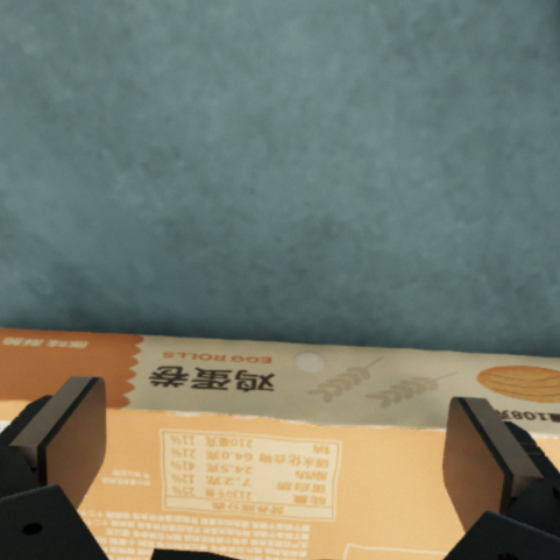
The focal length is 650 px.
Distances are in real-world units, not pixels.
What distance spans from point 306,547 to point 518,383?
0.093 metres

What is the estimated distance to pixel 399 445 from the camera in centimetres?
20.5

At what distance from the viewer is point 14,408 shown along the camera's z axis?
0.675 ft

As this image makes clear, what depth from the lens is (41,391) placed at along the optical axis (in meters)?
0.211

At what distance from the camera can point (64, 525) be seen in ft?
0.265

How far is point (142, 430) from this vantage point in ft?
0.678

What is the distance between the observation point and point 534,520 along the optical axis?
0.097 meters

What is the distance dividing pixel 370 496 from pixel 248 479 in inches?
1.59

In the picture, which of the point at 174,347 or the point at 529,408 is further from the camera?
the point at 174,347

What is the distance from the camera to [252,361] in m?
0.236

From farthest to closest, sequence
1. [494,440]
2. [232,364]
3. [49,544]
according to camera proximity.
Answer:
1. [232,364]
2. [494,440]
3. [49,544]

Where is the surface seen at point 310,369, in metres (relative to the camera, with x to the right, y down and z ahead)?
(0.011, 0.032, 0.233)

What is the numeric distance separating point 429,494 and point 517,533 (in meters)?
0.133

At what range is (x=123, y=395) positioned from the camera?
0.695 ft

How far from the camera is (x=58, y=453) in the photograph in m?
0.119

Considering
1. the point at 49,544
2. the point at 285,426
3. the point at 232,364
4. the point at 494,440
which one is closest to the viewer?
the point at 49,544

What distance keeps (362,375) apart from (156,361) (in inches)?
2.91

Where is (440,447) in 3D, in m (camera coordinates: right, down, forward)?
(0.050, 0.053, 0.205)

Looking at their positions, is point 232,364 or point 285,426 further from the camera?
point 232,364

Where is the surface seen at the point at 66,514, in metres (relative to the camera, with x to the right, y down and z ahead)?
(-0.028, 0.031, 0.083)

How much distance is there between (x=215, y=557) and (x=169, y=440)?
0.124 metres

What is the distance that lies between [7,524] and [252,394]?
0.453ft
